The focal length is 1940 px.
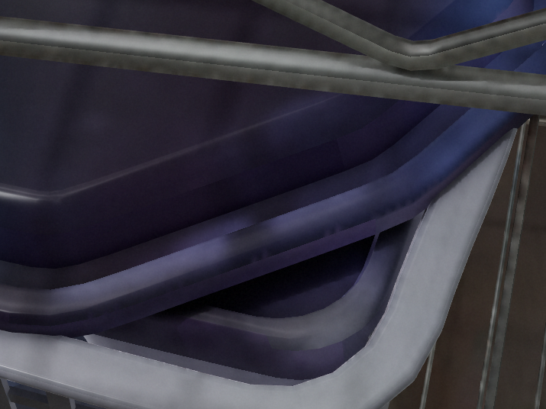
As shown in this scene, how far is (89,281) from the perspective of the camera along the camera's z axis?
1.391 feet

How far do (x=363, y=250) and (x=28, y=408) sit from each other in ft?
0.437

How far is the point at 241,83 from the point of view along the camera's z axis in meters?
0.440

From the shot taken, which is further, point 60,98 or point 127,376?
point 60,98

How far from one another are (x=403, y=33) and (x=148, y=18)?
6.0 cm

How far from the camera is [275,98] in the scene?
0.437 meters

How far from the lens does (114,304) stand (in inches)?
16.38

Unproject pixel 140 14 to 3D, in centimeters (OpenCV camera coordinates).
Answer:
(-3.1, -4.5, 45.5)

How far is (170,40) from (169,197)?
6.93 inches

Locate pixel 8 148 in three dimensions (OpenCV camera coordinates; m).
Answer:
(-0.059, -0.013, 0.434)

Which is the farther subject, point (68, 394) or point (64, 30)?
point (68, 394)

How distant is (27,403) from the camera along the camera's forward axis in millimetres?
469

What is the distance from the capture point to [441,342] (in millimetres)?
1350

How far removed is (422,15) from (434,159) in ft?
0.123

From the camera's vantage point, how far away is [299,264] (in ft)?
1.439

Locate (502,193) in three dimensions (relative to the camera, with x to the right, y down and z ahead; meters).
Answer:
(0.169, -0.008, 1.425)

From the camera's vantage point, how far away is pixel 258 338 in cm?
42.3

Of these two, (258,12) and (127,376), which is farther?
(258,12)

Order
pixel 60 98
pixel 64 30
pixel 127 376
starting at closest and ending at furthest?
pixel 64 30
pixel 127 376
pixel 60 98

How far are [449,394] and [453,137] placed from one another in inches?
35.60

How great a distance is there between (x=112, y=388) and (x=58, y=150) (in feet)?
0.189

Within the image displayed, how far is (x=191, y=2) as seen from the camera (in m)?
0.456

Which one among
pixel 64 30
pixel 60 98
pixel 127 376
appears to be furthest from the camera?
pixel 60 98
